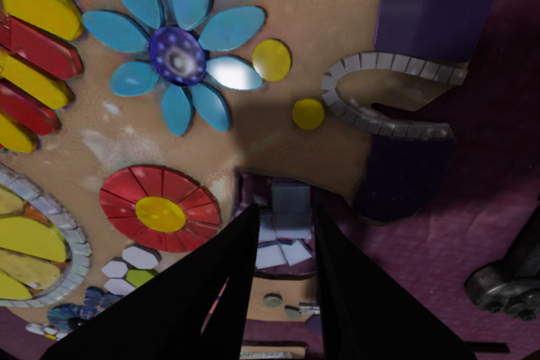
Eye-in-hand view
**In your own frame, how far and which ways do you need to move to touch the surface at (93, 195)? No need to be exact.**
Left 4 in, up 0 in, forward 0 in

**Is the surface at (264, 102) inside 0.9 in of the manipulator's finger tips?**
No

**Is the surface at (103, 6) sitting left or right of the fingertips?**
Left

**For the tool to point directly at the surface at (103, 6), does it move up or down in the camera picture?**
Up

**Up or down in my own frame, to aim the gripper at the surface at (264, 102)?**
Up

